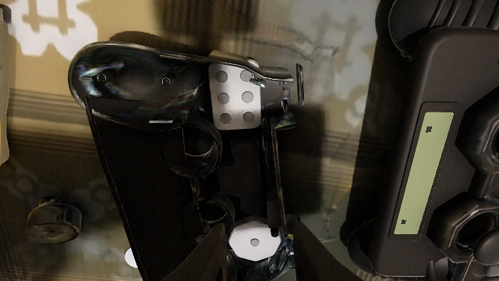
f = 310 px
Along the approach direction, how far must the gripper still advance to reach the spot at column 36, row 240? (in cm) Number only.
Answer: 4.2
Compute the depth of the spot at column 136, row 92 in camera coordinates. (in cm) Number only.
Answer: 13.4
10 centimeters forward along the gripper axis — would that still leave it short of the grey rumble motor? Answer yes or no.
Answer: no
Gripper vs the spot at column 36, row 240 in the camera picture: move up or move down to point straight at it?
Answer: down
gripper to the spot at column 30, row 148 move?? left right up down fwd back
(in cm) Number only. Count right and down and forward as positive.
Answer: (-12.6, -0.5, 6.1)
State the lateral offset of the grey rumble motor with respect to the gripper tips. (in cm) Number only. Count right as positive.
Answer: -10.9
